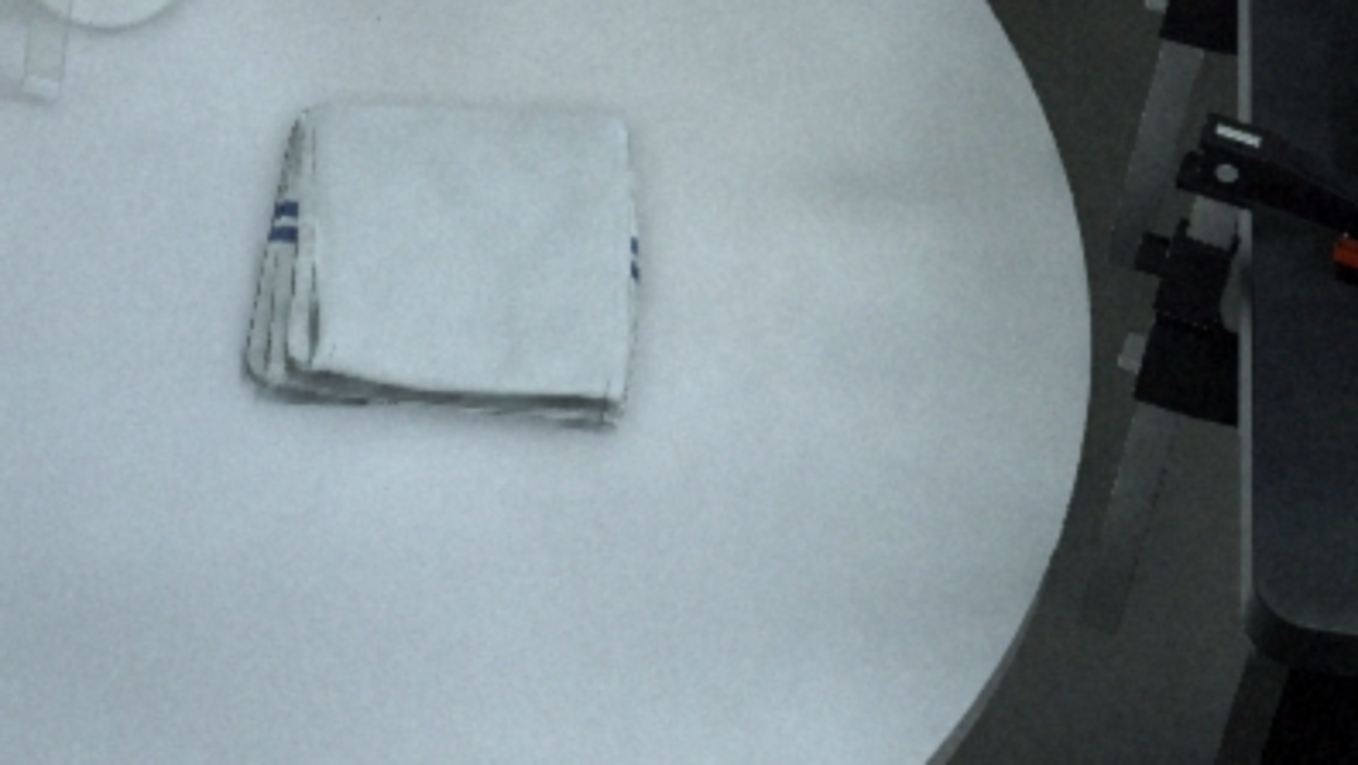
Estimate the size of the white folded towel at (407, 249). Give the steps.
Physical size: about 15.8 cm
Endpoints: (267, 236), (637, 272)
Size in pixels = sqrt((637 - 267)^2 + (272 - 236)^2) = 372 px
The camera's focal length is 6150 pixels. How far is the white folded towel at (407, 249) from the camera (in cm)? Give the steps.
Distance = focal length * physical size / size in pixels = 6150 * 15.8 / 372 = 261.2 cm
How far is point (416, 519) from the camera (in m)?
2.54
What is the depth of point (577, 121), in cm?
269.1
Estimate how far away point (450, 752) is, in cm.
245.3
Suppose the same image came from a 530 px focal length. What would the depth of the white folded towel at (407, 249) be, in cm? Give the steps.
Distance = focal length * physical size / size in pixels = 530 * 15.8 / 372 = 22.5 cm
